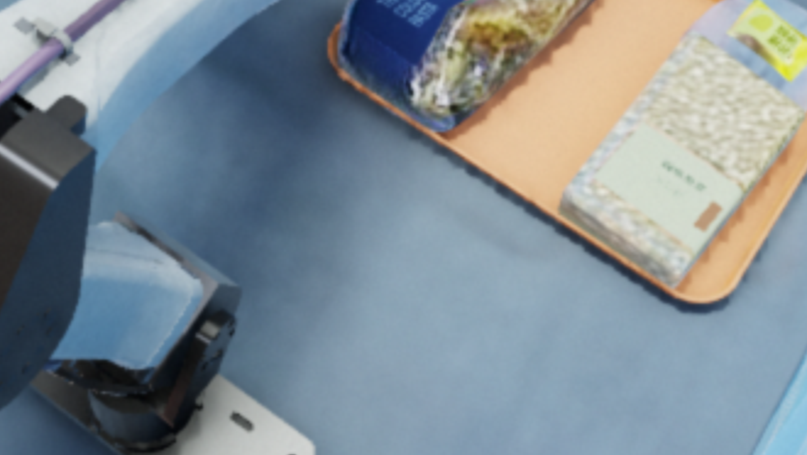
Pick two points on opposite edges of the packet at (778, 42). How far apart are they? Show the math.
Physical size ≈ 5.1 cm
Endpoints: (741, 14), (806, 64)
Apparent size = √((806 − 741)² + (64 − 14)²) = 82 px
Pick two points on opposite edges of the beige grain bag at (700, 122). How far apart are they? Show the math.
Physical size ≈ 8.7 cm
Endpoints: (648, 82), (765, 172)
Apparent size = √((765 − 648)² + (172 − 82)²) = 148 px
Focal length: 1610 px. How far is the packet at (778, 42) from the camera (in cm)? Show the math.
Distance = focal length × physical size / apparent size = 1610 × 5.1 / 82 = 100.1 cm
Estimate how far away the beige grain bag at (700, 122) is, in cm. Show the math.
Distance = focal length × physical size / apparent size = 1610 × 8.7 / 148 = 94.6 cm
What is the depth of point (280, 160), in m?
1.030
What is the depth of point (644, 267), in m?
0.966
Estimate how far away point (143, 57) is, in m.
0.581
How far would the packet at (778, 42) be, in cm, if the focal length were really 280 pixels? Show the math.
Distance = focal length × physical size / apparent size = 280 × 5.1 / 82 = 17.4 cm
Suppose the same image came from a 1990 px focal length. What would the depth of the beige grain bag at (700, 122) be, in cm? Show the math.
Distance = focal length × physical size / apparent size = 1990 × 8.7 / 148 = 117.0 cm
